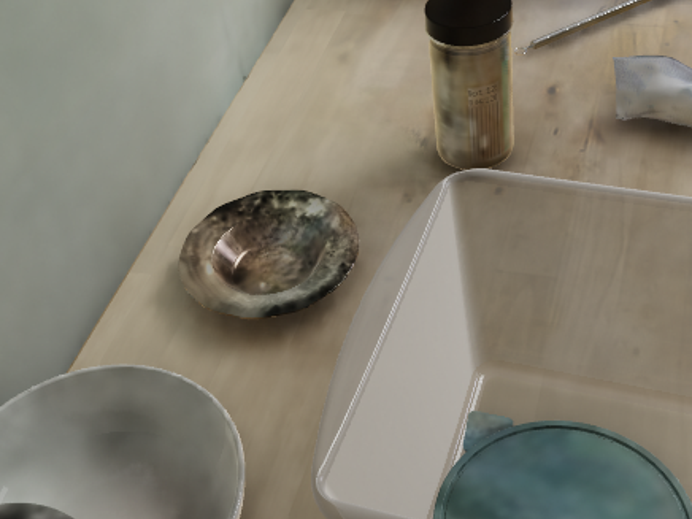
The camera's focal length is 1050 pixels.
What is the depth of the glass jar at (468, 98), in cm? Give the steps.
Physical span ≈ 4.6 cm
Edges: (433, 100), (512, 96)
Apparent span = √((512 − 433)² + (100 − 96)²) = 79 px
Depth = focal length × physical span / apparent span = 1050 × 4.6 / 79 = 61.1 cm
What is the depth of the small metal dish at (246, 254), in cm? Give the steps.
Physical span ≈ 10.4 cm
Edges: (179, 254), (358, 254)
Apparent span = 358 − 179 = 179 px
Depth = focal length × physical span / apparent span = 1050 × 10.4 / 179 = 61.0 cm
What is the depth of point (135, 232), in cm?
64.5
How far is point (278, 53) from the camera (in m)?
0.788
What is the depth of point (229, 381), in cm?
55.7
